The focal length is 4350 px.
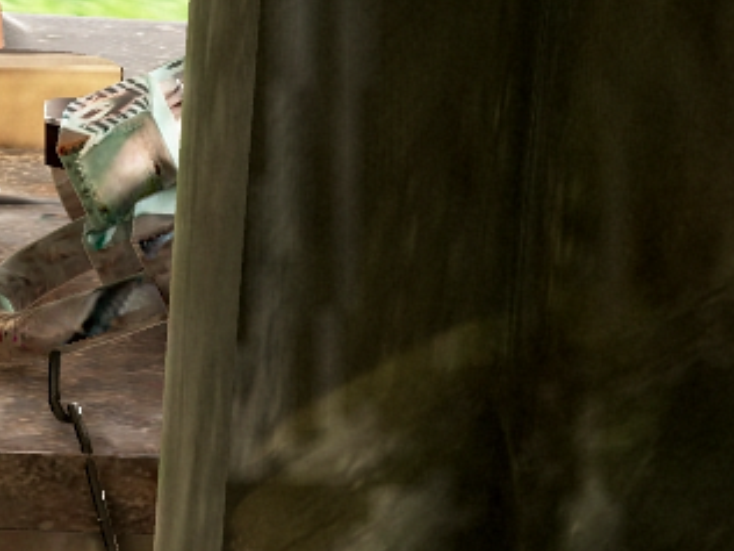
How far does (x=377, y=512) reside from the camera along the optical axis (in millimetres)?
1353

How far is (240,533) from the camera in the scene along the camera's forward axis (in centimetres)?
134.3

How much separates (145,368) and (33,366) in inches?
2.60

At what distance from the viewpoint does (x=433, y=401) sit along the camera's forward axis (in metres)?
1.345

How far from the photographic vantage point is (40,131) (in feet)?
9.483

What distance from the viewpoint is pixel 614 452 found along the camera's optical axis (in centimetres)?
133.2

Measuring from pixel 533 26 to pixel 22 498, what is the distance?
3.943 ft

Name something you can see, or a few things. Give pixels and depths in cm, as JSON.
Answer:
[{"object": "black power cable", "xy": [101, 503], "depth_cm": 245.2}]

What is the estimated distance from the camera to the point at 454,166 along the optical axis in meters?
1.316

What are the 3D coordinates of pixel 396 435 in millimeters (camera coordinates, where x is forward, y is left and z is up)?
(1347, -9, -50)

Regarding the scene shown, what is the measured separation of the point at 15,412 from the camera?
2.495 meters

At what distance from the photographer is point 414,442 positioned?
4.425 ft

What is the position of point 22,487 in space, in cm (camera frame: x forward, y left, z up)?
(245.4, 19.5, -12.0)

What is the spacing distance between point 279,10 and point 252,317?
98 millimetres

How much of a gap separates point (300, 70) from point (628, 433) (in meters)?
0.153
